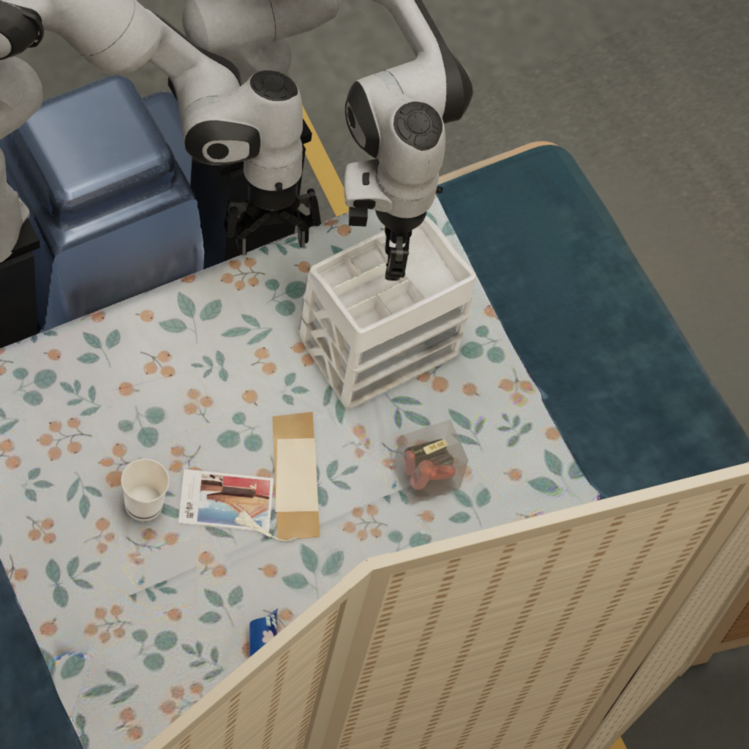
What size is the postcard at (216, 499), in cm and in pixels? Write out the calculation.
Physical size ≈ 14.0 cm
Edges: (181, 496), (271, 505)
Size in the image = sqrt((271 - 181)^2 + (505 - 496)^2) = 90 px
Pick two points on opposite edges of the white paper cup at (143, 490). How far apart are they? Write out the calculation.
Physical size ≈ 6.5 cm
Edges: (123, 490), (166, 490)
Size in the image = 166 - 123 = 43 px
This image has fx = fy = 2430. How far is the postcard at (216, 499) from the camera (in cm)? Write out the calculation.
Distance from the camera = focal length * physical size / size in the image = 2430 * 14.0 / 90 = 378.0 cm
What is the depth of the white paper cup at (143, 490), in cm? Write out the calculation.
Distance from the camera = focal length * physical size / size in the image = 2430 * 6.5 / 43 = 367.3 cm
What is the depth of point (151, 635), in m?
3.668
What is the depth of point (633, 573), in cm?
303.8
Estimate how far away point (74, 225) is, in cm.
403.6
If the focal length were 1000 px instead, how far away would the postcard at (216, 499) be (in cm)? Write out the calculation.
Distance from the camera = focal length * physical size / size in the image = 1000 * 14.0 / 90 = 155.6 cm
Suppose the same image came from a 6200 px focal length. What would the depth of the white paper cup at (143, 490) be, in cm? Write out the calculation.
Distance from the camera = focal length * physical size / size in the image = 6200 * 6.5 / 43 = 937.2 cm
